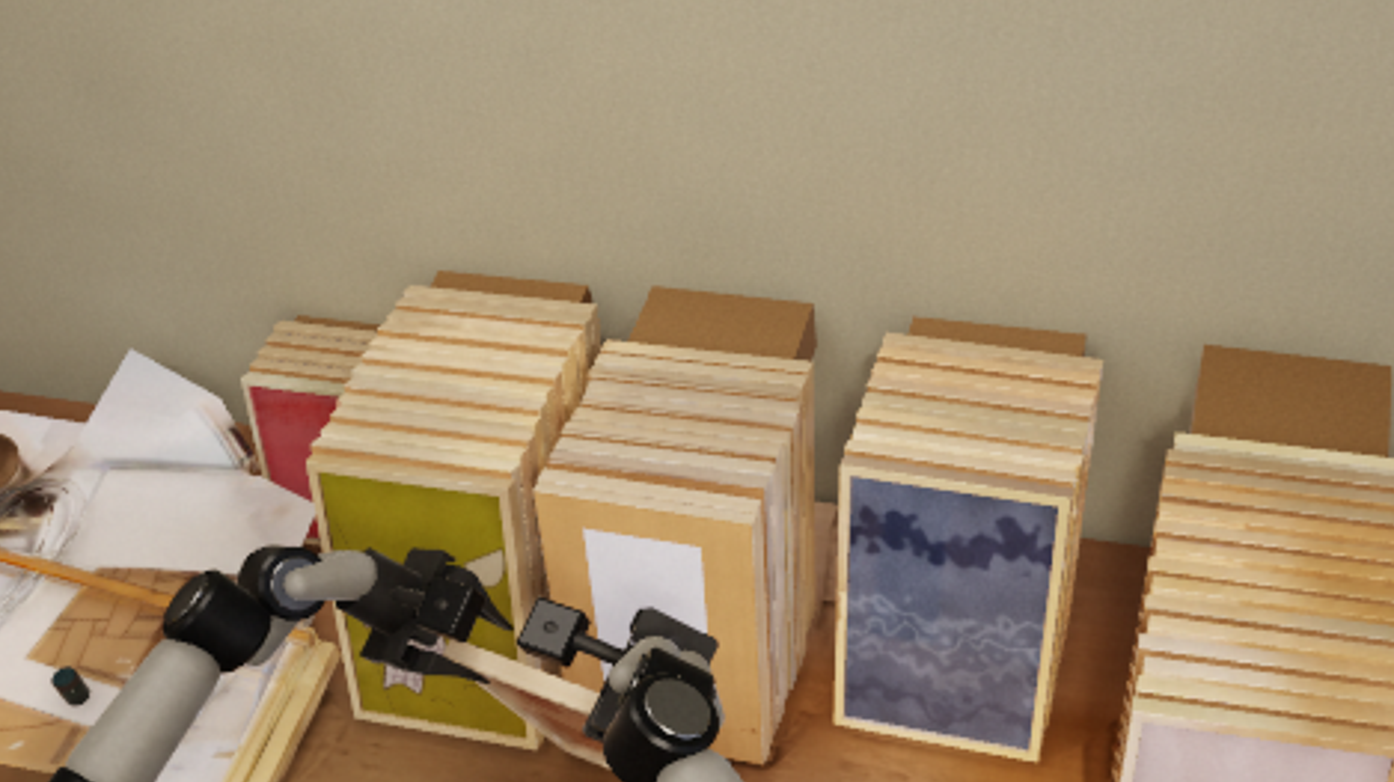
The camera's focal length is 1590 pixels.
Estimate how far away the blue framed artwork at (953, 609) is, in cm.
148.9
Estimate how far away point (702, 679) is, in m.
1.103
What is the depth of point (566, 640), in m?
1.188
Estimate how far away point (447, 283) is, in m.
1.651
